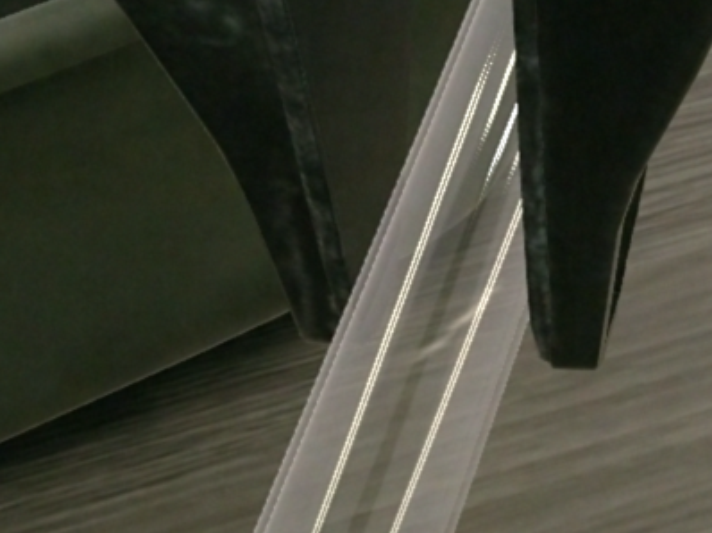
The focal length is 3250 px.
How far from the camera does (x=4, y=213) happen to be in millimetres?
448

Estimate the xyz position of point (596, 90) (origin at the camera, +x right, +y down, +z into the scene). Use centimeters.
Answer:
(2.3, -1.7, 30.4)

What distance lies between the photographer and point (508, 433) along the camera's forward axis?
0.47 metres

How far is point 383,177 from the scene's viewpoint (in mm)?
345

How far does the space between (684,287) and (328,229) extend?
176mm

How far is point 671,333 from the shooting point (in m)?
0.49

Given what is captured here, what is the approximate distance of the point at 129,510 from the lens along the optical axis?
1.519ft

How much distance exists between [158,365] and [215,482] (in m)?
0.03

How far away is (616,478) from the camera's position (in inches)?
17.82

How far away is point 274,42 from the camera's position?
12.26 inches

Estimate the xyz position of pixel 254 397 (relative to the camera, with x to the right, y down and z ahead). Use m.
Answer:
(-0.015, 0.020, 0.486)

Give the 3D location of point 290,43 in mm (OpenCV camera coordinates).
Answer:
(-6, -21, 311)

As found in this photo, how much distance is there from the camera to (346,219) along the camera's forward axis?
0.33 metres

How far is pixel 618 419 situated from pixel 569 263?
14.4 cm

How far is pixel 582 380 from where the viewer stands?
47.8 centimetres

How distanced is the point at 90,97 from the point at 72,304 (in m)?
0.03
